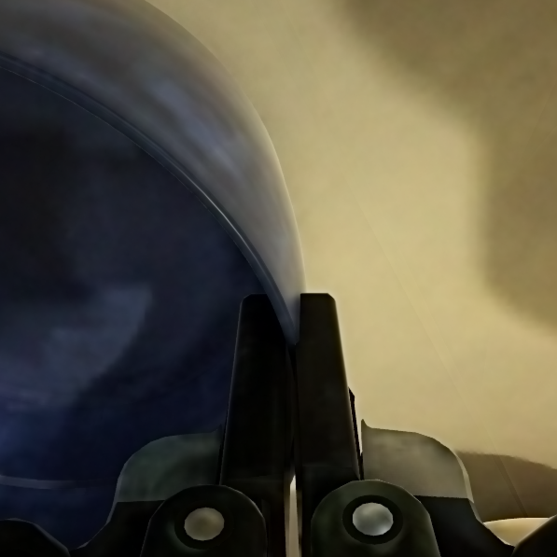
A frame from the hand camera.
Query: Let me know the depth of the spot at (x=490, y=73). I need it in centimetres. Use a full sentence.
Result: From the lens, the spot at (x=490, y=73) is about 18.2 centimeters away.
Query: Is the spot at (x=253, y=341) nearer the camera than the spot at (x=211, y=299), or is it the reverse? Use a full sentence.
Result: Comparing the spot at (x=253, y=341) and the spot at (x=211, y=299), the smaller distance from the camera belongs to the spot at (x=253, y=341).
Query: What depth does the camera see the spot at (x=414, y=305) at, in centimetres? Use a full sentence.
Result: From where the picture was taken, the spot at (x=414, y=305) is about 21.7 centimeters away.
